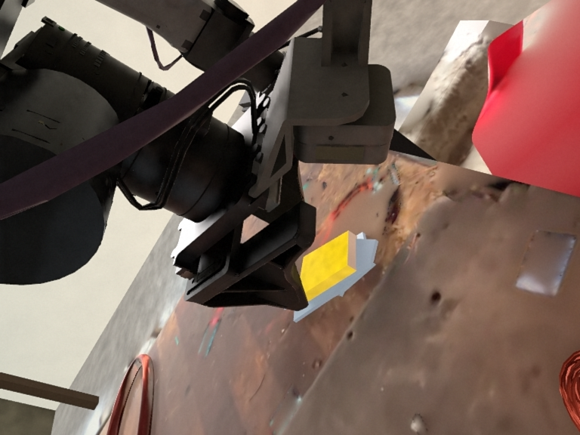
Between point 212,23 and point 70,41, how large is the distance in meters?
0.347

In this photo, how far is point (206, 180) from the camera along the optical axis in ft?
0.731

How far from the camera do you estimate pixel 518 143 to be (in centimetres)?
68.3

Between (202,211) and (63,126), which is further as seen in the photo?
(202,211)

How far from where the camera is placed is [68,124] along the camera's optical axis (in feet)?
0.473

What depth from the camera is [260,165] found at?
20.9 cm

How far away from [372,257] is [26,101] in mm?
218

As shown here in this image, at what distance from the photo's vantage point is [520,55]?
760 millimetres

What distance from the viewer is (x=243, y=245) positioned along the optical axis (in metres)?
0.242

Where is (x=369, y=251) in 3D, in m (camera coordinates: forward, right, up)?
(0.301, 0.054, -0.023)

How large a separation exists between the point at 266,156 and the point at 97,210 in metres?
0.079

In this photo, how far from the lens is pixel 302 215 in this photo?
0.206 m

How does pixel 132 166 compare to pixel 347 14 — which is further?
pixel 132 166

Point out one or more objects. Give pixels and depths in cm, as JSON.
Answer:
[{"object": "small yellow block", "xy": [322, 270], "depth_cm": 32.1}, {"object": "pale angular scraps", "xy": [365, 262], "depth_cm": 29.9}]

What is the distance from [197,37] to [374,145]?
1.317 feet

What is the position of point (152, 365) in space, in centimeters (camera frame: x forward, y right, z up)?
(54.8, -16.9, -18.2)

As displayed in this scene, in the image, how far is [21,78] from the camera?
0.158 metres
